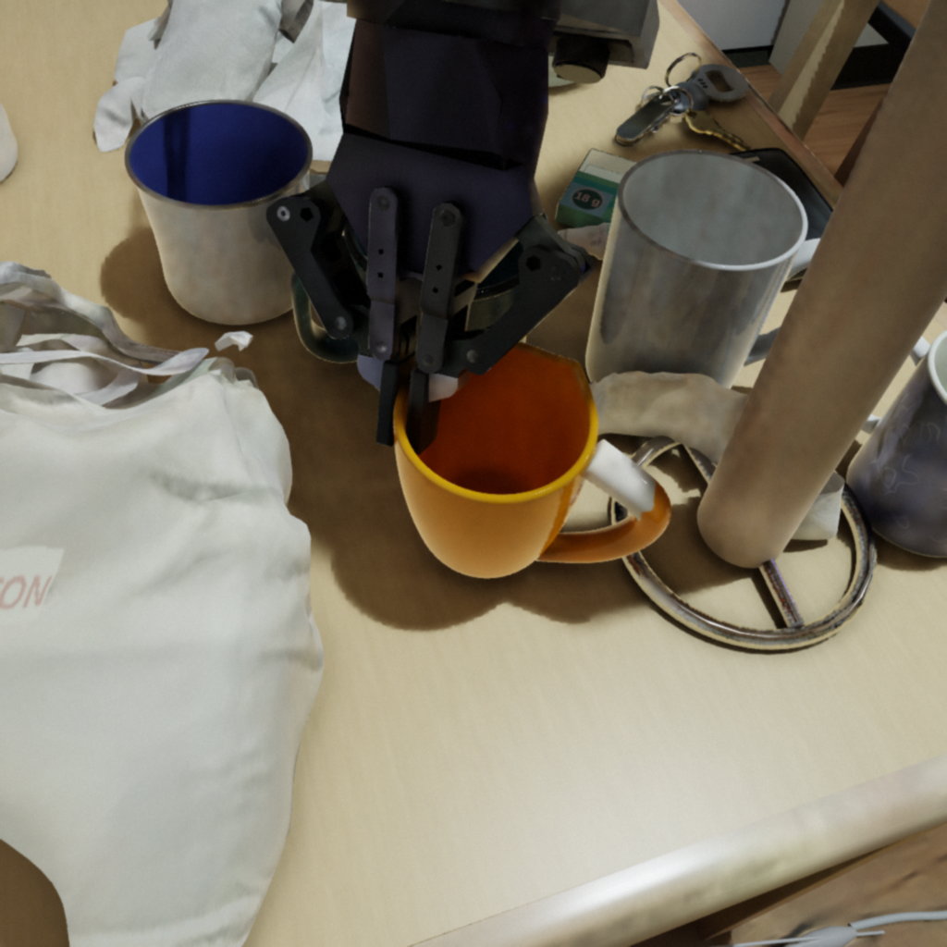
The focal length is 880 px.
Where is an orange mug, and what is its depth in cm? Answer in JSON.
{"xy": [528, 484], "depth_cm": 43.6}
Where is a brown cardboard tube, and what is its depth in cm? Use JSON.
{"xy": [839, 382], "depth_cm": 32.1}
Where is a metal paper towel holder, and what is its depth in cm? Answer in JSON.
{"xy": [867, 542], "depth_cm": 44.2}
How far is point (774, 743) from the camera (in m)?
0.387
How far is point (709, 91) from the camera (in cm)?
68.7
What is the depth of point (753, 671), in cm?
40.6
